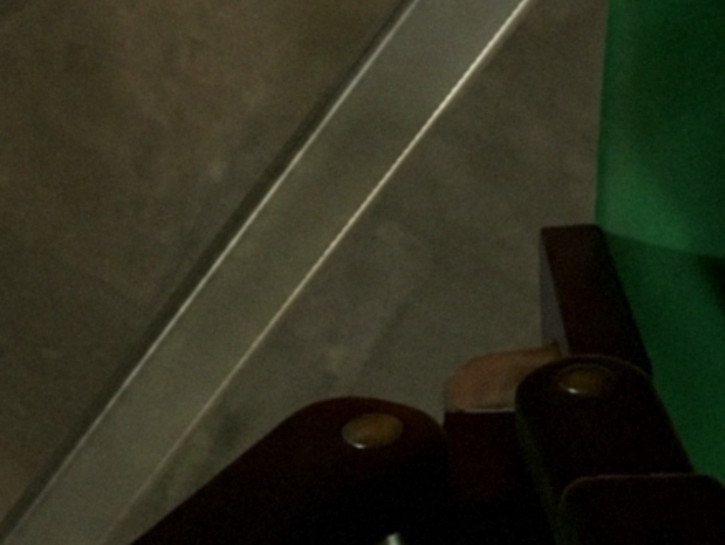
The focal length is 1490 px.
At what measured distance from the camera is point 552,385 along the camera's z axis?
12.4 centimetres

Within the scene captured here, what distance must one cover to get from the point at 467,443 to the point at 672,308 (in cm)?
4.3

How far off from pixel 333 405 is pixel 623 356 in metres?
0.028

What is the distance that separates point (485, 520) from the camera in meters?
0.120

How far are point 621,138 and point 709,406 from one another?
0.031 m

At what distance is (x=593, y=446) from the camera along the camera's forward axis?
0.115 meters

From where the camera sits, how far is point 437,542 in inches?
4.68

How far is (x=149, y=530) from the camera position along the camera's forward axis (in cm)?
10.9

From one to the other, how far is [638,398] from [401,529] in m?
0.023

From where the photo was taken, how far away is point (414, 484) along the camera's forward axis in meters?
0.116

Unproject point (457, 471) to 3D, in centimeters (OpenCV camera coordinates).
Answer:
(0.8, 1.7, 12.4)

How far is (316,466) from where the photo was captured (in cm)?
11.6

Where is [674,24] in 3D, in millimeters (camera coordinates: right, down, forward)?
(34, -27, 162)

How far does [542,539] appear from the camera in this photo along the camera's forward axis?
123mm

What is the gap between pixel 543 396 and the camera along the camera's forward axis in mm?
123

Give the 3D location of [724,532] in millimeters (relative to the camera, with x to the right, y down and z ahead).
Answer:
(23, 17, 96)
